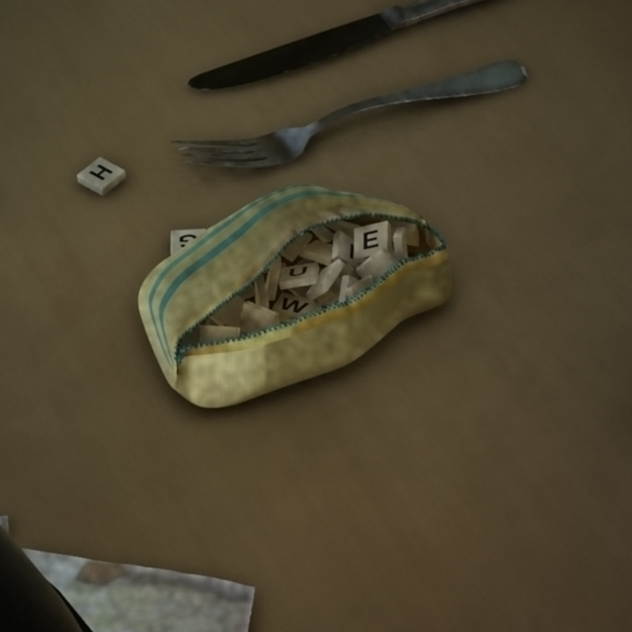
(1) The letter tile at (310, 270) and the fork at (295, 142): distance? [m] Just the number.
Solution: 0.12
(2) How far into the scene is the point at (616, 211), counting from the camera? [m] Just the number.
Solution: 1.24
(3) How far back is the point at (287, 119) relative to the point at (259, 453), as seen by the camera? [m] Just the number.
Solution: 0.17
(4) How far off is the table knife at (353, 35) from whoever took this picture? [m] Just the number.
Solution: 1.35
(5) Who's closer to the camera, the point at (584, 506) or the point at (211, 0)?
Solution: point at (584, 506)
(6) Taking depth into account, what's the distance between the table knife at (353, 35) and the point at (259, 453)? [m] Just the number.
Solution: 0.32
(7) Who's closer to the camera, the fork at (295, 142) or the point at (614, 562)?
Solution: point at (614, 562)
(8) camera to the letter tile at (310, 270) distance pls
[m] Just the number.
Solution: 1.19
